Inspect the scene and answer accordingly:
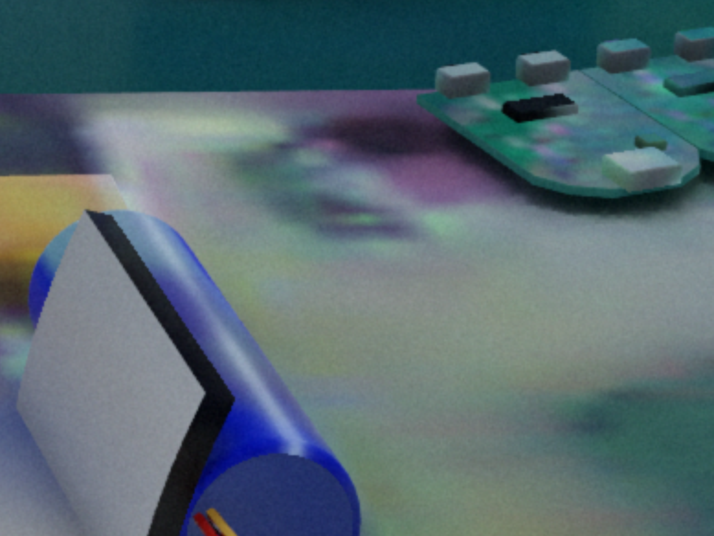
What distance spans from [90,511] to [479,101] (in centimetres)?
14.3

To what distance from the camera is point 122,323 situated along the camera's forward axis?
1.649ft

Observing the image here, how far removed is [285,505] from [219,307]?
4.0 centimetres

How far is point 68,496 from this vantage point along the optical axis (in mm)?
507

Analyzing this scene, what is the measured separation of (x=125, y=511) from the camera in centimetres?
48.8

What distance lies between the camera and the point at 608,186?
60.3cm

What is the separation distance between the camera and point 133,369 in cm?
49.6

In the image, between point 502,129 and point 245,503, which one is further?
point 502,129

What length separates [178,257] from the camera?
0.530 meters

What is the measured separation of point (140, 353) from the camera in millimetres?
495

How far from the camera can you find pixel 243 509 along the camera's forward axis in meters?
0.483

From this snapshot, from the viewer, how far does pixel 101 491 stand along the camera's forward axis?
496 millimetres

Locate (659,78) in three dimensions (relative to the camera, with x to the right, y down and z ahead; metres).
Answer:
(0.040, -0.025, 0.638)

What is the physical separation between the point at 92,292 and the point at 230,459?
3.9 centimetres

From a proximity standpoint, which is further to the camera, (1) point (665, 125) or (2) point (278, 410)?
(1) point (665, 125)

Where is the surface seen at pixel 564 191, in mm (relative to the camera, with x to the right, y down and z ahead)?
(26, -9, 603)

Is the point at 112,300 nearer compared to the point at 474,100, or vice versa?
the point at 112,300

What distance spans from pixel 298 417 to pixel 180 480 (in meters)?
0.017

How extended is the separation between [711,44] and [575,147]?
0.039m

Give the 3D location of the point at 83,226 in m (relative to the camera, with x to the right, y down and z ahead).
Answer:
(-0.029, -0.004, 0.522)

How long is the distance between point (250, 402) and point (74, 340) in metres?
0.031
